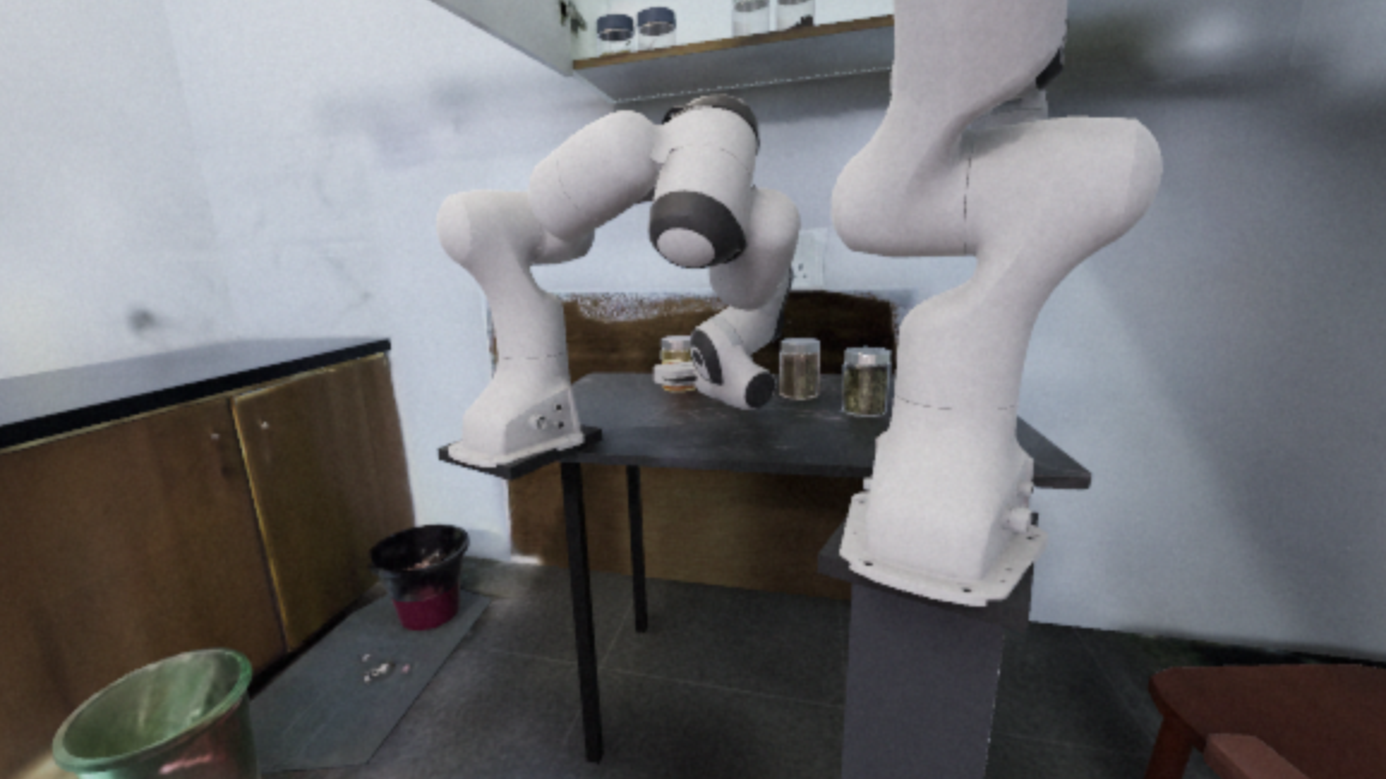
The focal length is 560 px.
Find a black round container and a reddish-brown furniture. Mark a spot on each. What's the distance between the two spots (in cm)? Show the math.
Black round container: pixel (423, 562), depth ≈ 169.0 cm
Reddish-brown furniture: pixel (1334, 725), depth ≈ 69.1 cm
Difference in the image plane ≈ 151.5 cm
Depth difference = 169.0 - 69.1 = 99.9 cm
Straight-line distance = √(difference in the image plane² + depth difference²) = √(151.5² + 99.9²) = 181.5 cm
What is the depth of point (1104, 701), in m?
1.274
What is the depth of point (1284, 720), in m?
0.701
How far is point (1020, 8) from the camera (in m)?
0.369
